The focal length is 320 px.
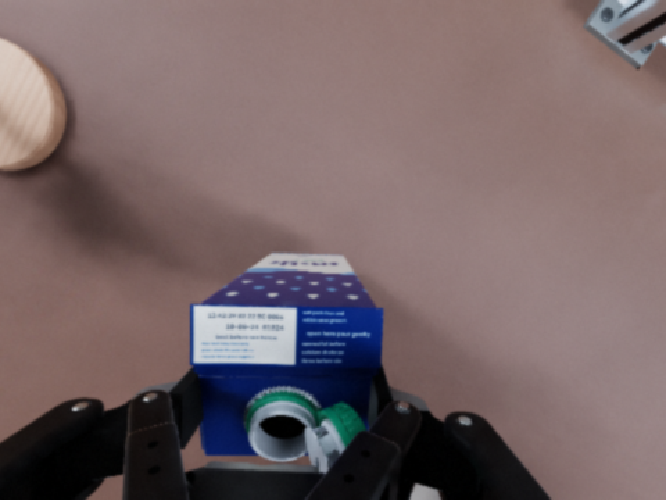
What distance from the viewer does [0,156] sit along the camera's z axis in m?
0.339

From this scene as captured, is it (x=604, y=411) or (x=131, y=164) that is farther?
(x=604, y=411)

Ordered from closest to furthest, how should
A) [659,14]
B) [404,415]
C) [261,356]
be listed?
[404,415]
[261,356]
[659,14]

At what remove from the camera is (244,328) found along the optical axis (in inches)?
4.84

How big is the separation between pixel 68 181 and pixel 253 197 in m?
0.209

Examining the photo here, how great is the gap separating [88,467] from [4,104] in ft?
1.375

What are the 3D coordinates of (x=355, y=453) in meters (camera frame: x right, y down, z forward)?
(0.006, 0.051, 0.079)

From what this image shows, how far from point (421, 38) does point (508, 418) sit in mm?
490

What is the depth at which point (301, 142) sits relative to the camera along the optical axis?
36.9cm

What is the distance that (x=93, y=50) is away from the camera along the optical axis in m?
0.350

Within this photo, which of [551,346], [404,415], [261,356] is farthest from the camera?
[551,346]

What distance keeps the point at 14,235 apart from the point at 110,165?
139 millimetres

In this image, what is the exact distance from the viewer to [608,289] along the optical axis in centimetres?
40.4

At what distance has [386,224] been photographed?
1.259ft

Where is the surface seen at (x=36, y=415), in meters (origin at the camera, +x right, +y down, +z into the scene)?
(-0.367, 0.206, 0.394)

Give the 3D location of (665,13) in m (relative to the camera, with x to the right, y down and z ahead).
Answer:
(0.324, -0.230, 0.306)

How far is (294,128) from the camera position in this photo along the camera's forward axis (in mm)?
367

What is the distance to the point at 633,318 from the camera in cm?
41.0

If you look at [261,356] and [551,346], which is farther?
[551,346]

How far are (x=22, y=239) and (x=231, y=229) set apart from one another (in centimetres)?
23.9

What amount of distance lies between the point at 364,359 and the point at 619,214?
1.467 feet

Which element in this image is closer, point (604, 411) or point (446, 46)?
point (446, 46)

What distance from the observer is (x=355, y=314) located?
124mm
